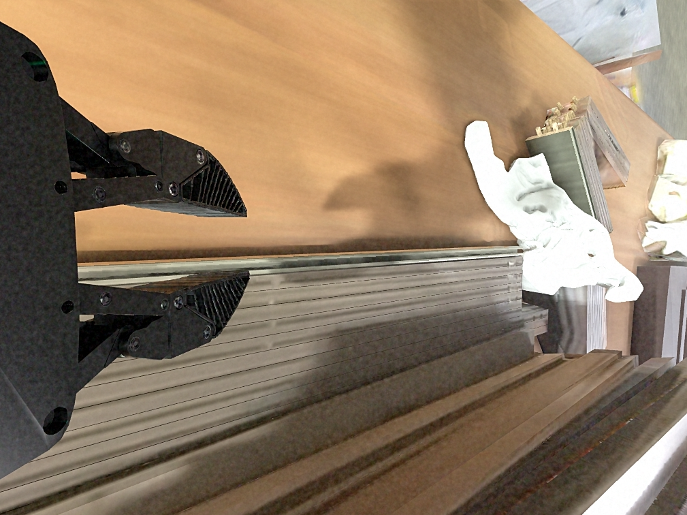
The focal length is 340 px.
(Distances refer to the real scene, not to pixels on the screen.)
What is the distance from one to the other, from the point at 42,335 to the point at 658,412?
1.027 feet

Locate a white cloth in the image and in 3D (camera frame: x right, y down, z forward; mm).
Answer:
(526, 196), at (258, -85, 482)

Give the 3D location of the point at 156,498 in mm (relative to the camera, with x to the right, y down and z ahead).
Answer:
(-107, 138, 196)

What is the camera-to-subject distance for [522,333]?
1.416ft

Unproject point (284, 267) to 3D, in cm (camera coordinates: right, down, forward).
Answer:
(-4.5, 0.8, 26.1)

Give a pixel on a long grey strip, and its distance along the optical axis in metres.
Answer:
(109, 273), 0.199 metres

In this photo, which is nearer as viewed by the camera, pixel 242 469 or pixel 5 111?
pixel 5 111

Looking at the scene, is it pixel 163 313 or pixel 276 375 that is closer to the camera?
pixel 163 313

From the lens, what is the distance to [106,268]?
0.629ft

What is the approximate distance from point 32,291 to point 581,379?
0.427 metres

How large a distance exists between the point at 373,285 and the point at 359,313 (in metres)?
0.028

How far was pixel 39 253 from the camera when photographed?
0.066 meters

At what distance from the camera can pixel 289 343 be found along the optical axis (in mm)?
259

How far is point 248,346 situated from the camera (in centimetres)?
24.2

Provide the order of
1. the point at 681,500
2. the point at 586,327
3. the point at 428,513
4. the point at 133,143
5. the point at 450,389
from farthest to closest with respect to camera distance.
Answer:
1. the point at 586,327
2. the point at 450,389
3. the point at 681,500
4. the point at 428,513
5. the point at 133,143

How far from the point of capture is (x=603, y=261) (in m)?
0.473

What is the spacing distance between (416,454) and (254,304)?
0.171 meters

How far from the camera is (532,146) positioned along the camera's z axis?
50.9 cm

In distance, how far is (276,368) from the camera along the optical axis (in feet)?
0.833
